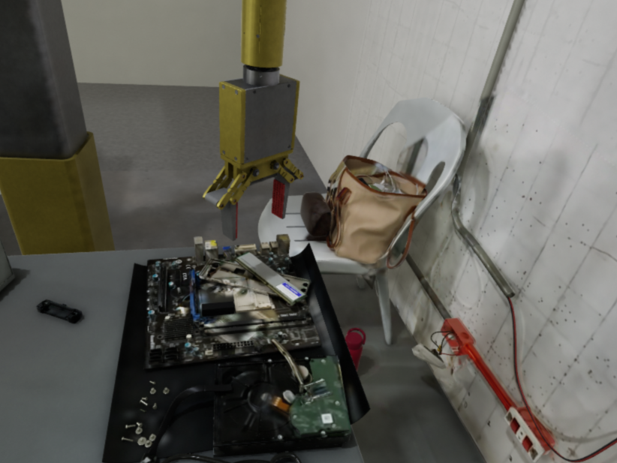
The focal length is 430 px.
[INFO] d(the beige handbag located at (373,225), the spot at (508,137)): 412 mm
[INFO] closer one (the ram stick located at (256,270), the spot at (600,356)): the ram stick located at (256,270)
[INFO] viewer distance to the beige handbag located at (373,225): 1239 mm
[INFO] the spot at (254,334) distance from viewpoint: 567 mm
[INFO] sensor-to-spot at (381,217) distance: 1234 mm
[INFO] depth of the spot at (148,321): 565 mm
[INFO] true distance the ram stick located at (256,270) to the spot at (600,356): 728 mm
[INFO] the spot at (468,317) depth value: 1276 mm
